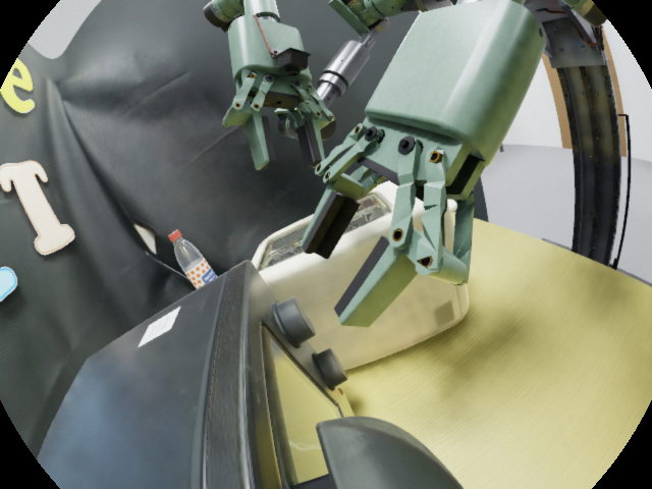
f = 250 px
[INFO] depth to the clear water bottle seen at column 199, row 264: 52 cm.
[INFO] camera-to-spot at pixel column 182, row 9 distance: 44 cm.
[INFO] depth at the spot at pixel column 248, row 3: 22 cm.
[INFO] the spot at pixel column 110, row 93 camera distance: 52 cm.
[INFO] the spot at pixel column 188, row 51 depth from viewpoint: 52 cm.
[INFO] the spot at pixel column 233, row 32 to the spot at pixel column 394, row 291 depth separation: 8 cm.
